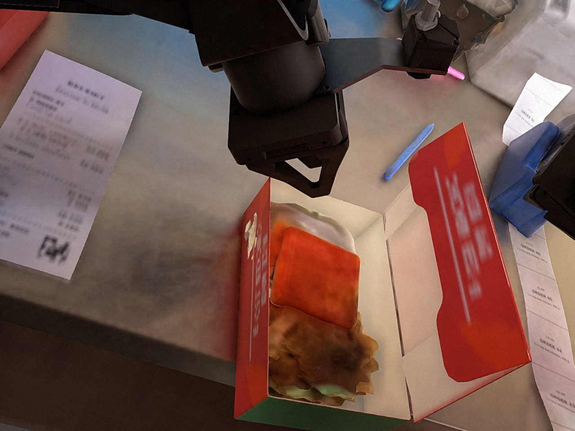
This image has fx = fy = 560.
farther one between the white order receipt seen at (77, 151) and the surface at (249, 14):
The white order receipt seen at (77, 151)
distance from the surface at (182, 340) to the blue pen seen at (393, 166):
0.303 metres
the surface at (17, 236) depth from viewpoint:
0.348 metres
